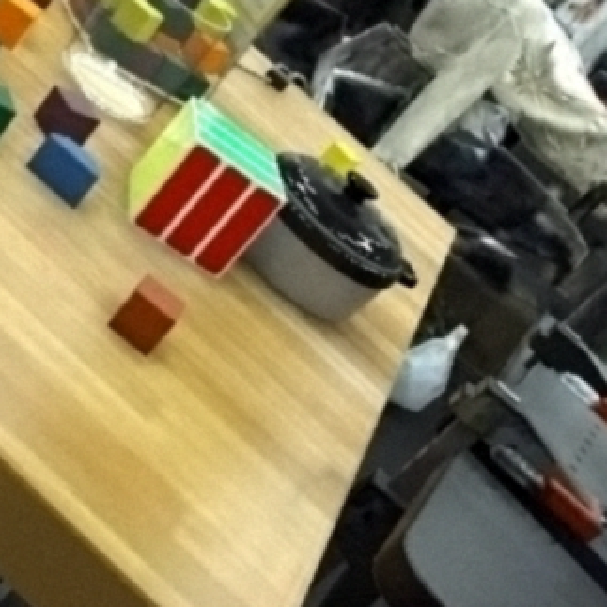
between the puzzle cube at <196, 156> and point <250, 93> which is further from camera
A. the puzzle cube at <196, 156> B. point <250, 93>
B. point <250, 93>
How far does the camera sit from the grey pot at <292, 260>?
A. 0.71 m B. 1.05 m
A. 0.71 m
distance camera point <156, 389>
A. 0.52 m B. 0.25 m
A. 0.52 m
i need the depth for the small orange cube at <8, 12>
A. 0.41 m B. 0.27 m C. 0.18 m D. 0.63 m
D. 0.63 m
What's the camera depth reading for point <98, 220>?
A. 0.99 m B. 0.62 m
B. 0.62 m
How far back from the lens is the black pot lid at <335, 213>?
A. 1.70 m B. 0.71 m C. 1.10 m D. 2.63 m
B. 0.71 m
Depth of point <21, 545> from the viewer?
A. 0.41 m B. 0.88 m
A. 0.41 m
Not the pixel distance, the real one: how far is the small orange cube at <8, 12> from the grey pot at <292, 260>?
A. 0.24 m B. 0.44 m
A. 0.24 m
